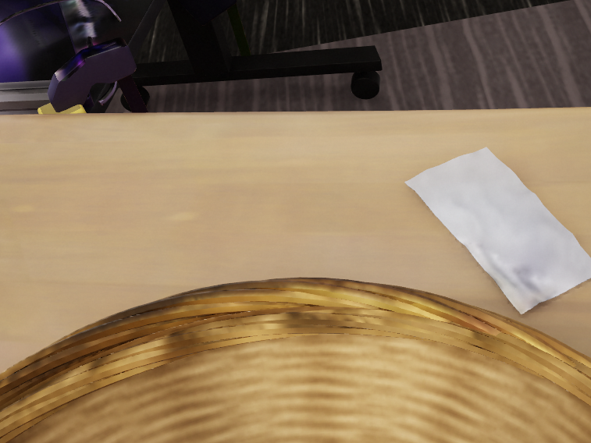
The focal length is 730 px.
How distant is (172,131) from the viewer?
13.00 inches

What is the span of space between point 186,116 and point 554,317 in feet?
0.609

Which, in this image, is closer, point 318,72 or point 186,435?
point 186,435

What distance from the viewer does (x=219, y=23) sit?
1.666m

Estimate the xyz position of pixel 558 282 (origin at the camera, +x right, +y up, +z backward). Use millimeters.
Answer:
(87, -20, -241)

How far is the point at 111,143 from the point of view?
1.094ft

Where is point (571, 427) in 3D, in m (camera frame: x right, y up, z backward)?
(0.062, -0.047, -0.164)

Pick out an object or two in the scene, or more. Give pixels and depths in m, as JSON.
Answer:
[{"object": "small white rectangular sheet", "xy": [480, 202], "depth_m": 0.267}, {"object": "wicker basket", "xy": [33, 373], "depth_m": 0.177}]

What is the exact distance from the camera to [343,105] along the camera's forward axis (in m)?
1.772

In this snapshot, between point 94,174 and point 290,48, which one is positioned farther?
point 290,48

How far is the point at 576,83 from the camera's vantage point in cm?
167.0

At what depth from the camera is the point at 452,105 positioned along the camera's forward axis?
5.580ft

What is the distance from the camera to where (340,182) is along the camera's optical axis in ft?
0.953

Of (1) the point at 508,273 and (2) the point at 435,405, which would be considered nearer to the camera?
(2) the point at 435,405

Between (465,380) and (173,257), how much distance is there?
139 millimetres

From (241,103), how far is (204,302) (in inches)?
66.81

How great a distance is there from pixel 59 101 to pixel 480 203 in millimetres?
427

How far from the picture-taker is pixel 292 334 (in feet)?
0.624
